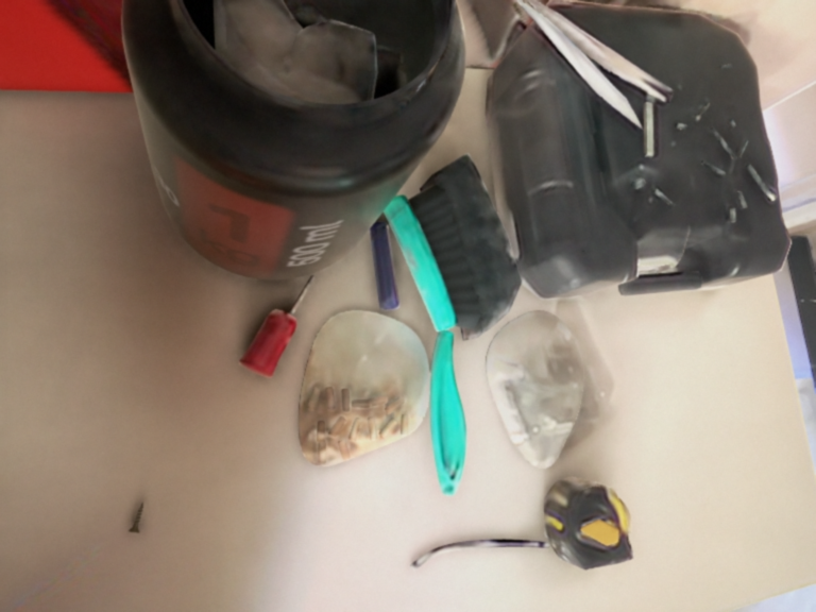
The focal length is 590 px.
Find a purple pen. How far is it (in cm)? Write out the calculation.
Pixel: (378, 239)
Opposite edges: (377, 222), (390, 310)
Size in pixels = sqrt((390 - 377)**2 + (310 - 222)**2) = 89 px
Real size ~ 6.6 cm
Distance = focal length * real size / size in pixels = 590 * 6.6 / 89 = 43.8 cm
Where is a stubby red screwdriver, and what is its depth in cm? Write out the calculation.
Pixel: (277, 334)
Opposite edges: (253, 371), (313, 276)
Size in pixels = sqrt((313 - 253)**2 + (371 - 276)**2) = 112 px
Real size ~ 8.0 cm
Distance = focal length * real size / size in pixels = 590 * 8.0 / 112 = 42.1 cm
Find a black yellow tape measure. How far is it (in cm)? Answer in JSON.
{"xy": [596, 512], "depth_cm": 42.6}
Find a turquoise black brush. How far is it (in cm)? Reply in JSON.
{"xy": [462, 271], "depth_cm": 42.3}
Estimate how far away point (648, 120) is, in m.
0.41
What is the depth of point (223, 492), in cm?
39.0
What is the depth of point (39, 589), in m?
0.35
